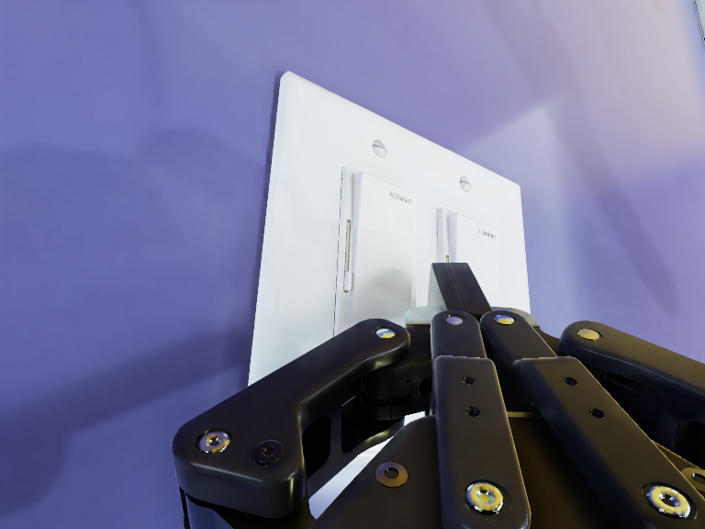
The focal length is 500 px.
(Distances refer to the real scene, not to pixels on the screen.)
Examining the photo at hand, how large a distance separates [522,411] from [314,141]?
0.109 metres

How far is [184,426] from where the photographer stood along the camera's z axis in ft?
0.288

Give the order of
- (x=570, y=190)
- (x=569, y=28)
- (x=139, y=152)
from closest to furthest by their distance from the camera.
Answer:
1. (x=139, y=152)
2. (x=570, y=190)
3. (x=569, y=28)

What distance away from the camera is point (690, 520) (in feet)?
0.220

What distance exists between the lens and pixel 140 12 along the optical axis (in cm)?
14.9

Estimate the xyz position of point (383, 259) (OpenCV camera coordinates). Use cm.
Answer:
(1.0, -0.2, 16.9)

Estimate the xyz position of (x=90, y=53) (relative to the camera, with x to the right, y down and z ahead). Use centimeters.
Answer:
(-7.2, -5.8, 13.7)

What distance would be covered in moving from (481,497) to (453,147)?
0.582 ft

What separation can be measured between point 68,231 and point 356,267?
0.267ft

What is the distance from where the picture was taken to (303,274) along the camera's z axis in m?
0.153

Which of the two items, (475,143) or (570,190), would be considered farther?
(570,190)

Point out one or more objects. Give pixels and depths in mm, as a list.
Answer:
- light switch [383,216]: 173 mm

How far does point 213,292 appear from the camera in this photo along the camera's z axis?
141mm

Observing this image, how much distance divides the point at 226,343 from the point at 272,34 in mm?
111

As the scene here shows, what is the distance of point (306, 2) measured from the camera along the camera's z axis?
192mm

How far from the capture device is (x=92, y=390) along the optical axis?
0.117 metres

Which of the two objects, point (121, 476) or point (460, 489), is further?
point (121, 476)

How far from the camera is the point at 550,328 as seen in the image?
233 mm
